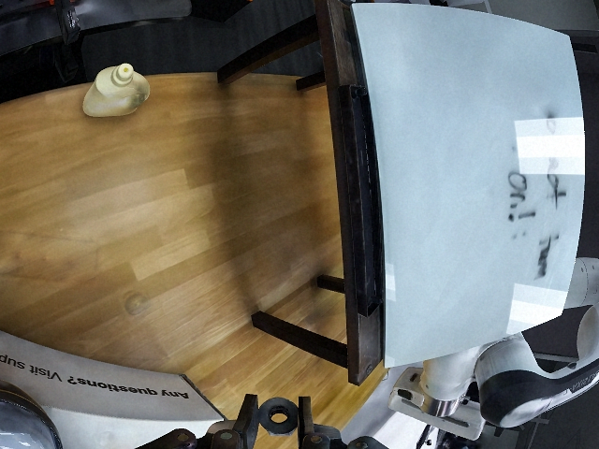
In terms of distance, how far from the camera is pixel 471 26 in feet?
0.64

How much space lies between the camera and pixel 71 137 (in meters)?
0.21

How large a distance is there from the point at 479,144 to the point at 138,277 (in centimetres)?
38.8

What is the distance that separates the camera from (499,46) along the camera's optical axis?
0.20 meters

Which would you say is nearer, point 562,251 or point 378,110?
point 378,110

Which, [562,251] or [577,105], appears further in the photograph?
[562,251]

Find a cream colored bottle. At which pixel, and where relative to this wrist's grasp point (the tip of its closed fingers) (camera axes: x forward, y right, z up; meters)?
(119, 100), offset (0.062, -0.150, 0.218)

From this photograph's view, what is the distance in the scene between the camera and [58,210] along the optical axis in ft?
0.68

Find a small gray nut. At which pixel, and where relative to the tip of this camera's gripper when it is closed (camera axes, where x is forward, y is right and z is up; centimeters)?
(290, 412), offset (-0.1, 0.7, -0.1)

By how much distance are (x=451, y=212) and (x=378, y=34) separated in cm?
18.3

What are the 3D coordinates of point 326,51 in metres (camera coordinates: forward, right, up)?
(0.207, 0.023, 0.147)

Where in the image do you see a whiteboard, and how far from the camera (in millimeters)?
[453,132], 227 millimeters

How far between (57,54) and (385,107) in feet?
1.28

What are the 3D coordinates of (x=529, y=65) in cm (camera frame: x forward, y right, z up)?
(19.8, 25.2, 17.5)

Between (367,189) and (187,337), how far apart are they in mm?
286

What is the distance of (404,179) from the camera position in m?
0.24

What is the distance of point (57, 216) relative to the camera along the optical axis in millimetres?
208

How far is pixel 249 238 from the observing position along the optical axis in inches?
15.62

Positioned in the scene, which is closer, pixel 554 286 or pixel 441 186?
pixel 441 186

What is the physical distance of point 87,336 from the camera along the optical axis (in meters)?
0.23
